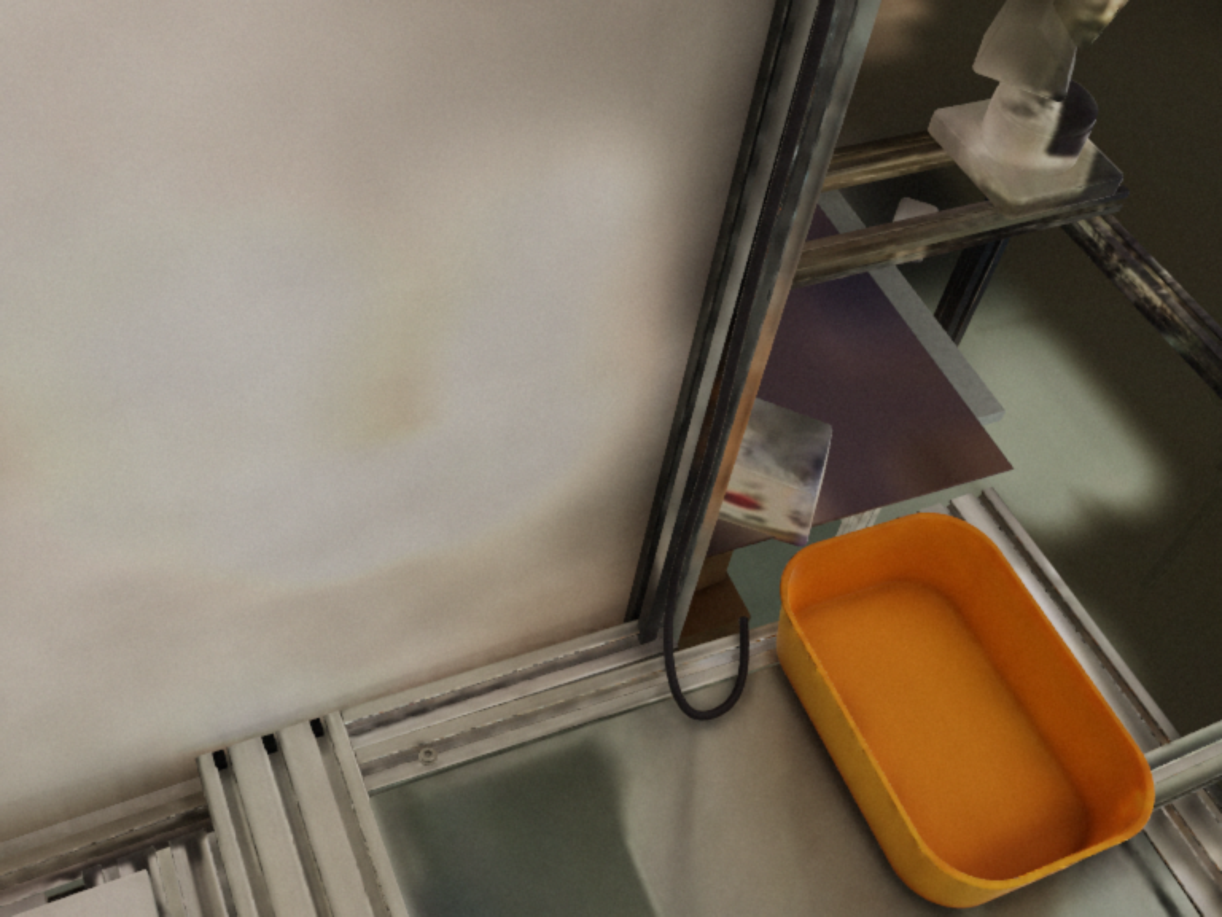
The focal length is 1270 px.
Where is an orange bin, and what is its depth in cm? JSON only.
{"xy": [936, 607], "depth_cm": 90.1}
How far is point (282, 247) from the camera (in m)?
0.508
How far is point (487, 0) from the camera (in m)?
0.461
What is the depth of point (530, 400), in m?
0.652
